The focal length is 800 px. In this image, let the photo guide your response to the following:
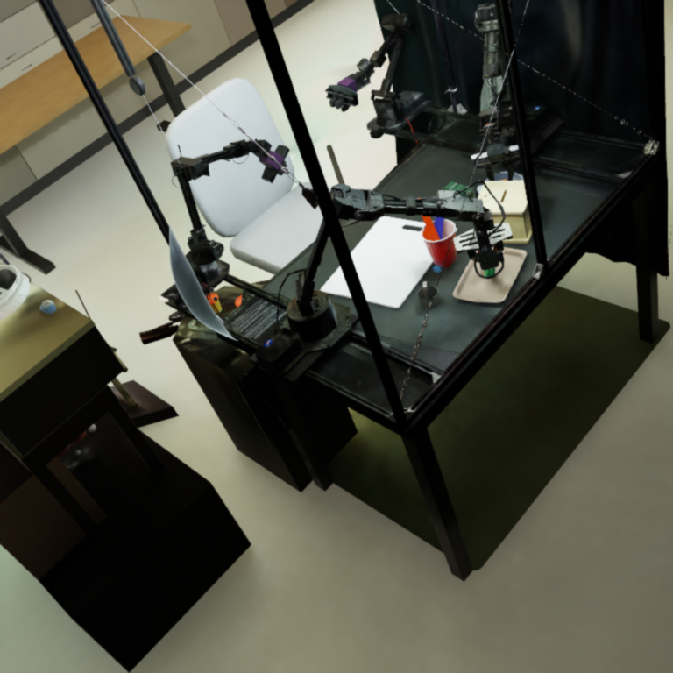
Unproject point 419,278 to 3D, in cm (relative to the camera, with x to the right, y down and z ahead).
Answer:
(23.6, -16.6, 228.9)

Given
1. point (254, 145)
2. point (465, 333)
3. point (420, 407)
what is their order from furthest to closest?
1. point (254, 145)
2. point (465, 333)
3. point (420, 407)

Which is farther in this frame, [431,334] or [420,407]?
[431,334]

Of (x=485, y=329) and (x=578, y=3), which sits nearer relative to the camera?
(x=485, y=329)

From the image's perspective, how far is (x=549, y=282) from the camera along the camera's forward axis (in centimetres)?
215.8

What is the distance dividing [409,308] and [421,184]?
0.59 meters

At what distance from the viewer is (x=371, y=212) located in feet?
6.36

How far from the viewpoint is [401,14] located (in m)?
2.77

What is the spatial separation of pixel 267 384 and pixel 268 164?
0.71 m

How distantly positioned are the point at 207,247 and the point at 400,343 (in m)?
0.71

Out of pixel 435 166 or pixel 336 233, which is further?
pixel 435 166

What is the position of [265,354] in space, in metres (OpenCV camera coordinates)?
(-0.186, 0.047, 2.127)

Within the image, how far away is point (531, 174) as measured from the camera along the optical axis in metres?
1.95

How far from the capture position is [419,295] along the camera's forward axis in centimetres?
221.0

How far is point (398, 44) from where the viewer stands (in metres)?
2.84

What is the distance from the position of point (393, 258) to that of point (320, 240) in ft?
1.39

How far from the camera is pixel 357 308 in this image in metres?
1.67

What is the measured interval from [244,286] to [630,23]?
4.333 ft

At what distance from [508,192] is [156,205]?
97.7 cm

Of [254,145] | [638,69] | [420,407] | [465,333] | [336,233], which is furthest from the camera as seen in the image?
[254,145]

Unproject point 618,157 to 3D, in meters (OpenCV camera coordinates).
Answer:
(0.854, -0.543, 2.440)

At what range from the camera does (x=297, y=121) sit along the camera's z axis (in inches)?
54.24

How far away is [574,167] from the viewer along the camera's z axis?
2.44 meters
